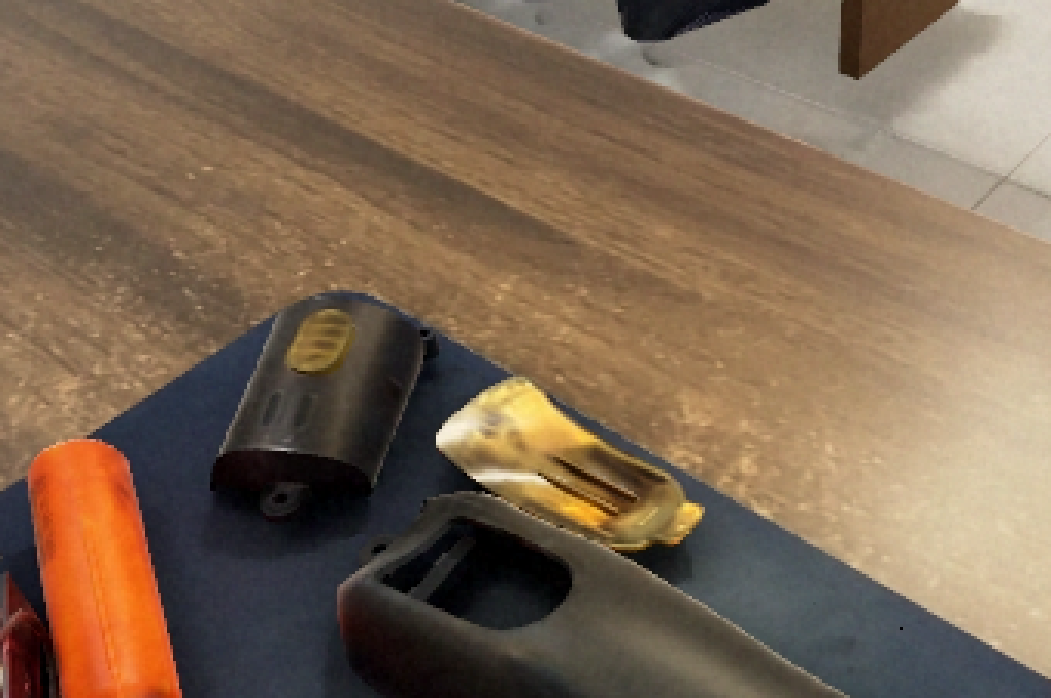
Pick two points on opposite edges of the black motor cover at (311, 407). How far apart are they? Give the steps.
Actual size ≈ 3.3 cm
Edge pixels: (250, 381), (390, 441)
Size in pixels = √((390 - 250)² + (441 - 381)²) = 152 px
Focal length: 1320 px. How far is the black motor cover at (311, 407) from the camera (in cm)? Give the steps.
Distance from the camera = focal length · actual size / size in pixels = 1320 · 3.3 / 152 = 28.7 cm
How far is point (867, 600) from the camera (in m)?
0.256
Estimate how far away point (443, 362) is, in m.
0.308
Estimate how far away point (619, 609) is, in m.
0.229
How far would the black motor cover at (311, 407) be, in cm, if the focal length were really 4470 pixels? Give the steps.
Distance from the camera = focal length · actual size / size in pixels = 4470 · 3.3 / 152 = 97.0 cm
